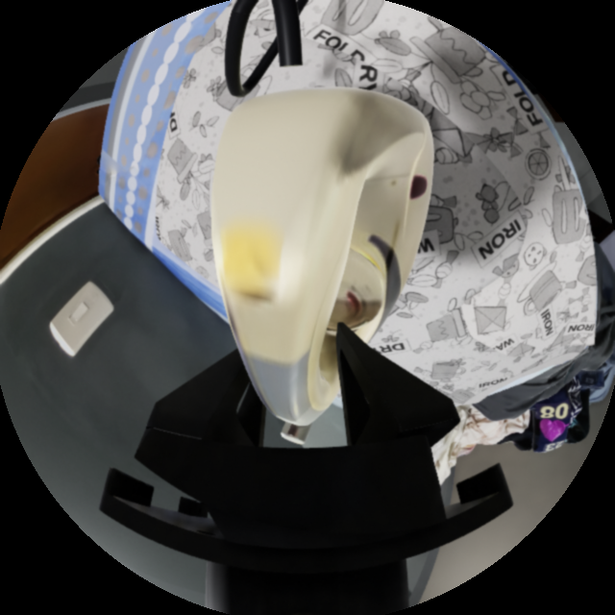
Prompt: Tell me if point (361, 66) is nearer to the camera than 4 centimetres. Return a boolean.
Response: False

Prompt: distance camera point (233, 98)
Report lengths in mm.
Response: Around 128 millimetres.

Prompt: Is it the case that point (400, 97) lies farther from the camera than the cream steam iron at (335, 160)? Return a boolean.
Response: True

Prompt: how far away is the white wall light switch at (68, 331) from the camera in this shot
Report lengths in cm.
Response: Around 19 centimetres.

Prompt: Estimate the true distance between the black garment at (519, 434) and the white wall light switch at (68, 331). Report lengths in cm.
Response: Around 102 centimetres.

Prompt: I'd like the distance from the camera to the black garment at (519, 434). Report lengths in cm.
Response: Around 32 centimetres.

